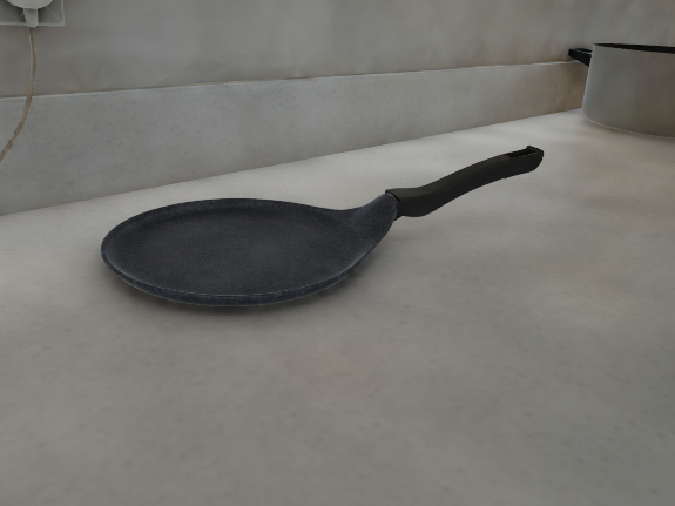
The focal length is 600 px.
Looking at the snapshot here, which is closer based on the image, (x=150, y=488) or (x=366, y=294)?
(x=150, y=488)

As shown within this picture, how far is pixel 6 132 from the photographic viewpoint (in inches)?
20.60

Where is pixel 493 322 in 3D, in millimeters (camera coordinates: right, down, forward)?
(105, 47, 406)

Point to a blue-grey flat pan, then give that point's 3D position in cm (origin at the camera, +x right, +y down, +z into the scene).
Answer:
[166, 247], at (-13.8, -0.5, 48.4)

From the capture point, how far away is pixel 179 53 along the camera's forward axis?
0.625 meters

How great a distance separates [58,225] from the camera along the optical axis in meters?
0.527

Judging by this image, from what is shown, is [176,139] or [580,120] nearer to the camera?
[176,139]

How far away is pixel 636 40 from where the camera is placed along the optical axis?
147.7 centimetres

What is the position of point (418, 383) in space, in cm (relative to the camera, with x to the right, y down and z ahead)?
(4.5, 7.3, 33.6)

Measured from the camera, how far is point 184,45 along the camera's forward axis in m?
0.627

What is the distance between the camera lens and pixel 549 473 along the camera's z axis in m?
0.276

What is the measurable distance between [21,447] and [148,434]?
5.5 centimetres

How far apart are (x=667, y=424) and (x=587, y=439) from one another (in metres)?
0.050

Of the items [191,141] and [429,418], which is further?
[191,141]

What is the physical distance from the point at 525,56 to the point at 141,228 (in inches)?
34.47

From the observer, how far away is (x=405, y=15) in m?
0.854

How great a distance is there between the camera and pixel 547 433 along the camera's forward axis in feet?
0.991

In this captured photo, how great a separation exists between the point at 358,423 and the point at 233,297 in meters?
0.129
